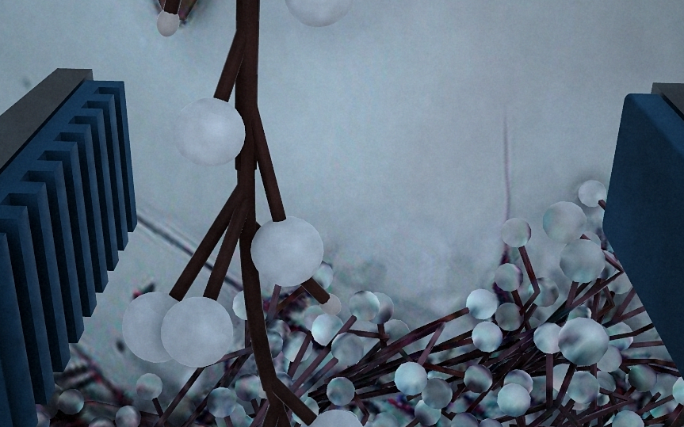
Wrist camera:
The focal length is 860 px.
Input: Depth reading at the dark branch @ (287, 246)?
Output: Close to 0.129 meters.
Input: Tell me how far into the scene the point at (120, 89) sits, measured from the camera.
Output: 0.084 meters from the camera.
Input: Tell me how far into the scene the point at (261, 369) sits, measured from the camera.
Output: It's 0.138 meters away.
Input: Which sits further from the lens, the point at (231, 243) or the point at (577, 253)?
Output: That's the point at (577, 253).
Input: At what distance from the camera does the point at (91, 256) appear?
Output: 0.078 meters from the camera.
